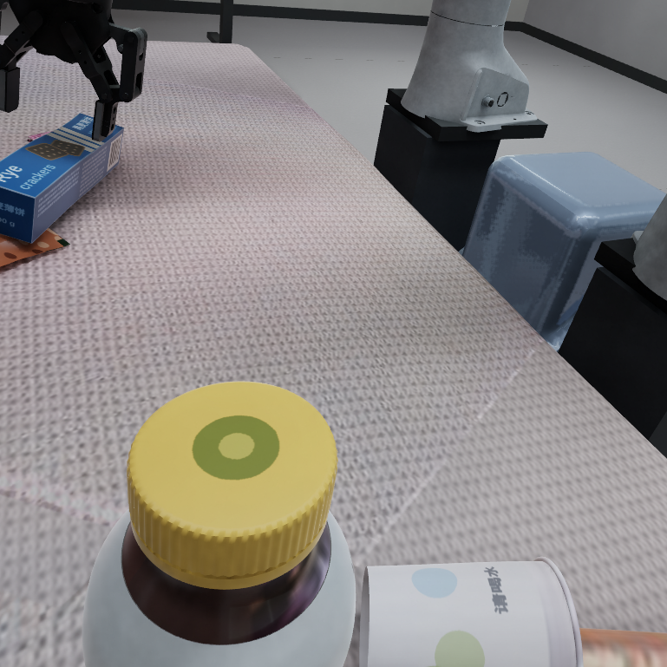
Q: What's the depth of the blue cracker box at (74, 159) in this frame? No need to be exact. Answer in a sentence.
A: The blue cracker box at (74, 159) lies at roughly 56 centimeters from the camera.
Q: How long would a straight line from the blue cracker box at (74, 159) to point (429, 364) be? No need to be exact. Answer in a sentence.
A: distance from the blue cracker box at (74, 159) to point (429, 364) is roughly 38 centimeters
Q: Would you say the white paper cup at (473, 640) sits under 50 centimeters away from the camera? True or false?
A: True.
